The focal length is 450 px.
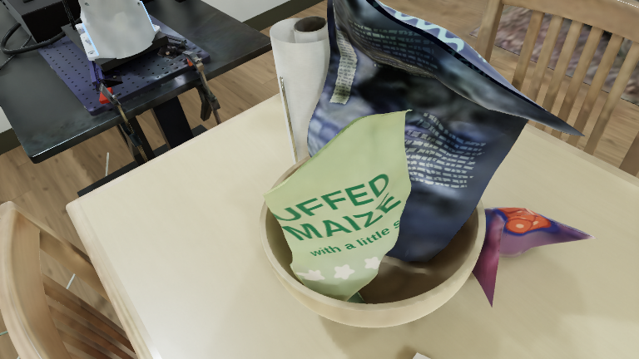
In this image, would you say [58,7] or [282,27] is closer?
[282,27]

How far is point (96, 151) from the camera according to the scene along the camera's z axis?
87.39 inches

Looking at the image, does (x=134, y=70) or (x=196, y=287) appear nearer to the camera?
(x=196, y=287)

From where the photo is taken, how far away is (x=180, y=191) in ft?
2.697

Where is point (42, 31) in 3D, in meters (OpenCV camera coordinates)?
(-0.767, -0.411, 1.256)

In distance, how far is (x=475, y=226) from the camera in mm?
556

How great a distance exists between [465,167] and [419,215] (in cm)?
9.0

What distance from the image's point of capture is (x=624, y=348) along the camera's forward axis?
1.777 feet

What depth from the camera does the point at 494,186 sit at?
29.26 inches

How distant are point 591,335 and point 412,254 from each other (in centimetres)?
23.4

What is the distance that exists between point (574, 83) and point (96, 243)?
1.059m

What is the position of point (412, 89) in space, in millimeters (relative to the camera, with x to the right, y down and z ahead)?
(108, -105, 529)

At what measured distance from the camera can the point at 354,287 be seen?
0.528 meters

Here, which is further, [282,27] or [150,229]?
[150,229]

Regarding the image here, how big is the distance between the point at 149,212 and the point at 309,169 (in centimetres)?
53.4

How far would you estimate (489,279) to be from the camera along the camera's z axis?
0.544 meters

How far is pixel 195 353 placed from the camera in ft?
1.971
